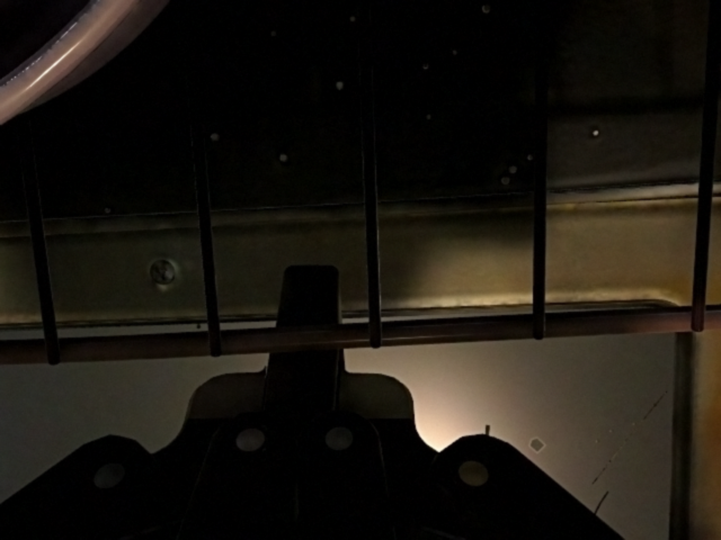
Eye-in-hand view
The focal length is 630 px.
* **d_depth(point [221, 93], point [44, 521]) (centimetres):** 8.6
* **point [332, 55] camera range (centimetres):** 16.7
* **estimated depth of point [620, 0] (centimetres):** 16.8
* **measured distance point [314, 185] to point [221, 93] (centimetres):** 3.4
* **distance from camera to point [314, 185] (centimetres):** 16.7
